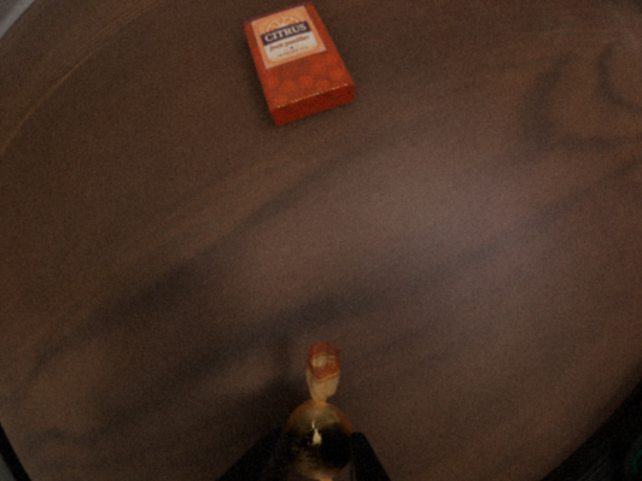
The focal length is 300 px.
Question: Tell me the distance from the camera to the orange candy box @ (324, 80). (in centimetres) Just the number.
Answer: 11.2

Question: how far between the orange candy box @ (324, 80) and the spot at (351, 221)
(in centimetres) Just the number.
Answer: 6.1

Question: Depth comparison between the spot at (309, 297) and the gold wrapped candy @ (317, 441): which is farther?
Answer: spot at (309, 297)

